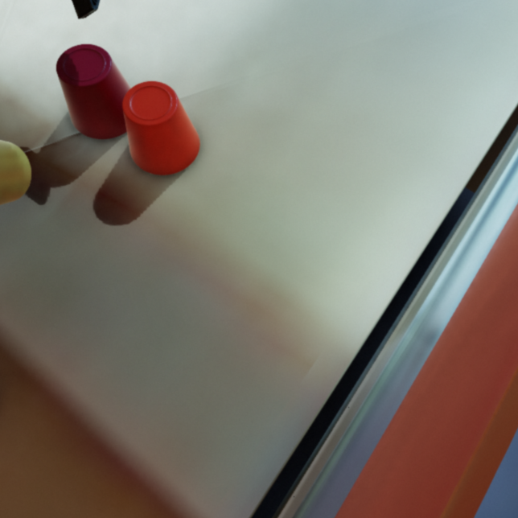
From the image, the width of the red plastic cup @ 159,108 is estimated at 0.07m.
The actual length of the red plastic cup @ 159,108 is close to 0.10m.
